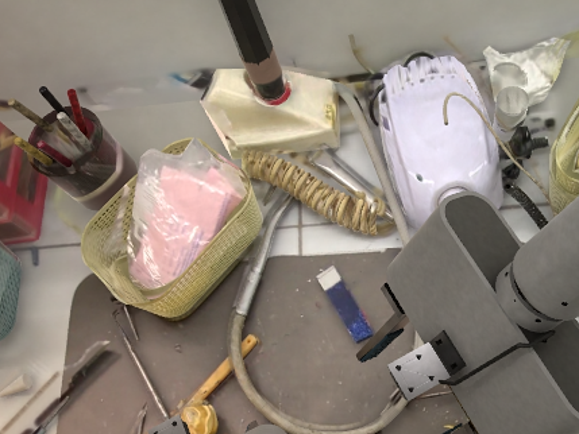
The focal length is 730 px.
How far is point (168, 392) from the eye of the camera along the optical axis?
71.0cm

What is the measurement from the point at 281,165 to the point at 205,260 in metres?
0.14

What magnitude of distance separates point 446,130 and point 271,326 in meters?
0.25

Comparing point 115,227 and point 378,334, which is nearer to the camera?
point 378,334

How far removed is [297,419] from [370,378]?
77 millimetres

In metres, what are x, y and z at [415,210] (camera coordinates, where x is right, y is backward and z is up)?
(0.120, -0.691, 0.006)

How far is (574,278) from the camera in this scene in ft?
1.28

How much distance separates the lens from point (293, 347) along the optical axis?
0.70 metres

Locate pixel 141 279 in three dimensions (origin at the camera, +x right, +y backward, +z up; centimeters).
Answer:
(-14.7, -72.6, -6.2)

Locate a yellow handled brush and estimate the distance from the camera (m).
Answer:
(226, 364), 0.700 m

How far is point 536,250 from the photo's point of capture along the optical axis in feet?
1.34

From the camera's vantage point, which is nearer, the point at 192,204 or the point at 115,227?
the point at 192,204

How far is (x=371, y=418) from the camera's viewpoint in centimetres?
66.6

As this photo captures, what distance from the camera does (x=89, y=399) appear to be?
722mm

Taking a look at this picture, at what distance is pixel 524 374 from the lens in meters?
0.44

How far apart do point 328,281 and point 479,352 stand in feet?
0.86

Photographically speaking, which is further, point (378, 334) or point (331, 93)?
point (331, 93)

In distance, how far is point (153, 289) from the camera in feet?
2.37

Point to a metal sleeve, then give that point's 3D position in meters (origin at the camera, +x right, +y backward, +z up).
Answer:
[249,293], at (-0.039, -0.715, -0.074)
